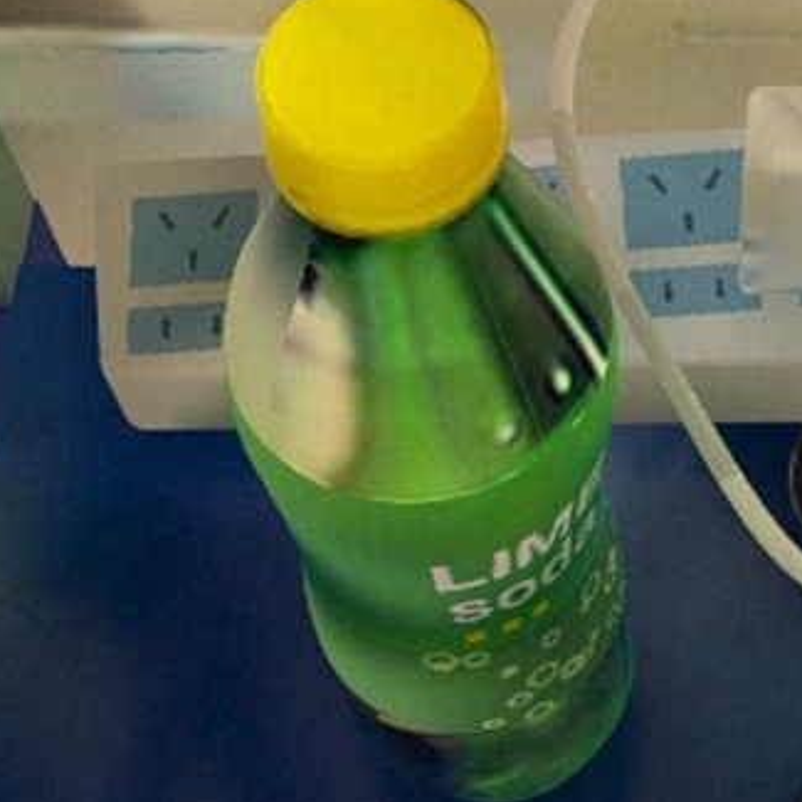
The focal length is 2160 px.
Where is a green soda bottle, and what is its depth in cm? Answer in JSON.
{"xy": [349, 383], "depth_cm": 31.2}
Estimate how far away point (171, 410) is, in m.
0.514
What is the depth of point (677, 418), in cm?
51.6
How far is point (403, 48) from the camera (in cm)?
27.8
